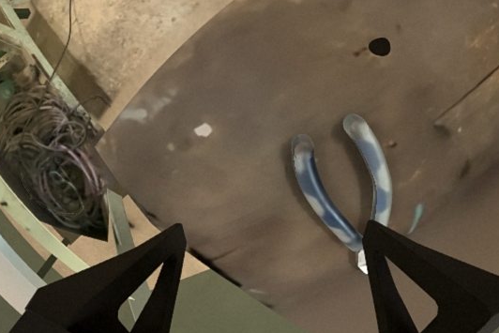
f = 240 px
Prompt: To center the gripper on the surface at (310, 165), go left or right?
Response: right

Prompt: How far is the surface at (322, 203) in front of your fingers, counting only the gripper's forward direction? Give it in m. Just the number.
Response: 0.046

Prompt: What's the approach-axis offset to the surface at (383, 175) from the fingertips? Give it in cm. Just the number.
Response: 4.5

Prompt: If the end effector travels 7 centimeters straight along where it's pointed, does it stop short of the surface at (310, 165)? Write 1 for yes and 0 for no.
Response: 0

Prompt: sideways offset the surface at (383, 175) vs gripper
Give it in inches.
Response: 2.9 right

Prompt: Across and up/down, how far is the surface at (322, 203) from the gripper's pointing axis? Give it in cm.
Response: 3.4 right; 1.4 down

